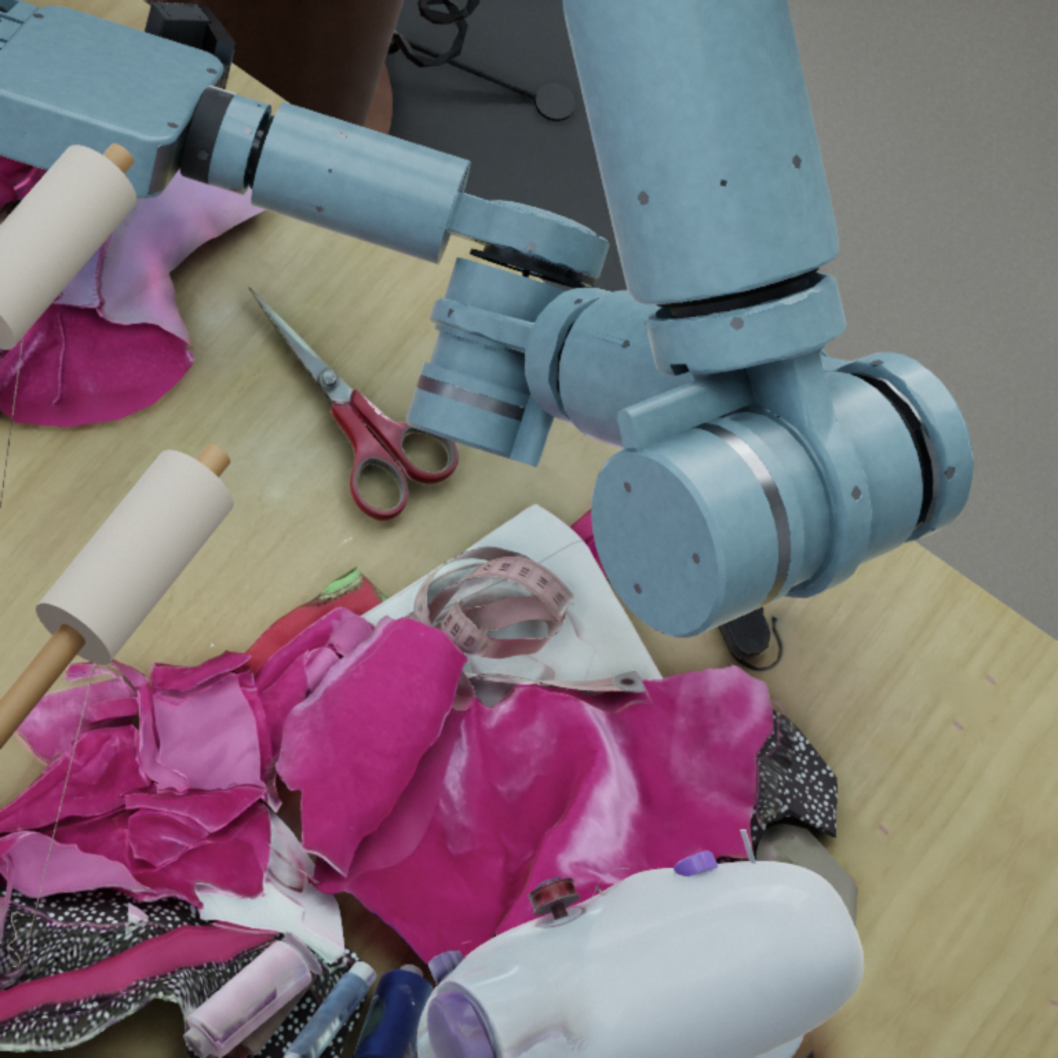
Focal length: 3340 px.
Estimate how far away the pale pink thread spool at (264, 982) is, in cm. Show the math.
True size ≈ 6.7 cm
Edge pixels: (189, 1046), (307, 947)
Apparent size = √((307 − 189)² + (1046 − 947)²) = 154 px
Distance from the camera = focal length × true size / apparent size = 3340 × 6.7 / 154 = 145.3 cm
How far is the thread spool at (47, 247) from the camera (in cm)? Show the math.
True size ≈ 2.4 cm
Edge pixels: (8, 215), (77, 272)
Apparent size = √((77 − 8)² + (272 − 215)²) = 89 px
Distance from the camera = focal length × true size / apparent size = 3340 × 2.4 / 89 = 90.1 cm
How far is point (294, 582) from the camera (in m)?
1.60
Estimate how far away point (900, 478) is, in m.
1.26
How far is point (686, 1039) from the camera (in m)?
1.38
